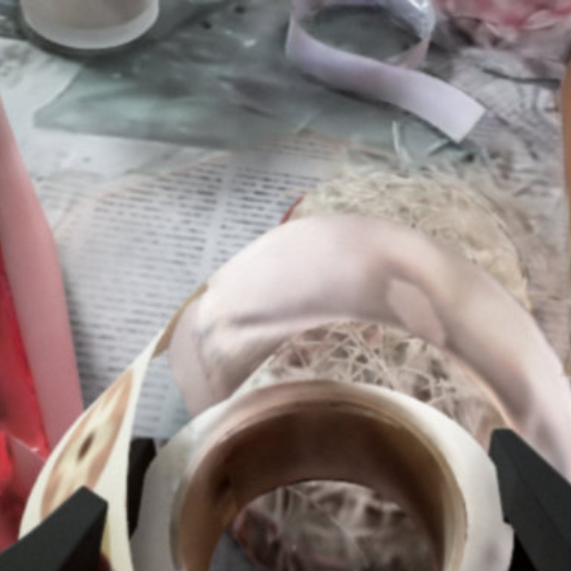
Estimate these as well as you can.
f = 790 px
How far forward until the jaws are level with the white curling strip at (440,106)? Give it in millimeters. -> 300mm
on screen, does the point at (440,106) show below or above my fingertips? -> Above
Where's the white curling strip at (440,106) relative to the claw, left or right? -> Right
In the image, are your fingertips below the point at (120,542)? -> No
